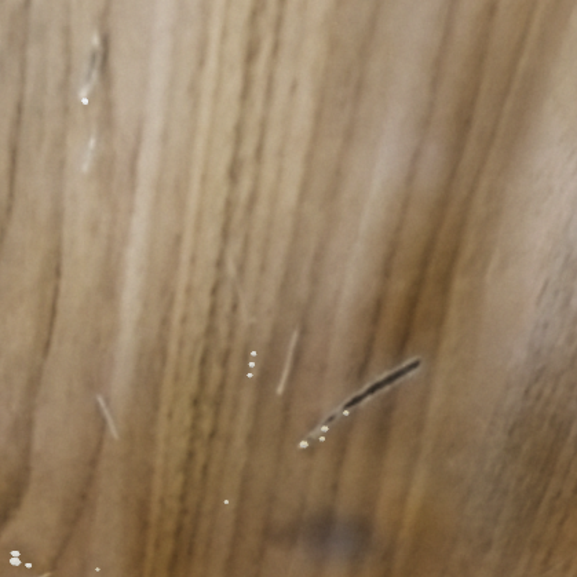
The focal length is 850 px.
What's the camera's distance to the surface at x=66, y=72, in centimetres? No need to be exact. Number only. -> 17
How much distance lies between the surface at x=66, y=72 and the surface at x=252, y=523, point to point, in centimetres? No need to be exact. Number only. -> 13
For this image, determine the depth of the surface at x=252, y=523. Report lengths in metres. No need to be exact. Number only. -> 0.23
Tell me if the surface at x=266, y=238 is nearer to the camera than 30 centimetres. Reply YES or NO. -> YES.
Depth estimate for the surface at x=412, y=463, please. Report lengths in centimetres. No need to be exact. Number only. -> 22
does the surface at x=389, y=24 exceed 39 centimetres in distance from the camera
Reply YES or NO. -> NO.
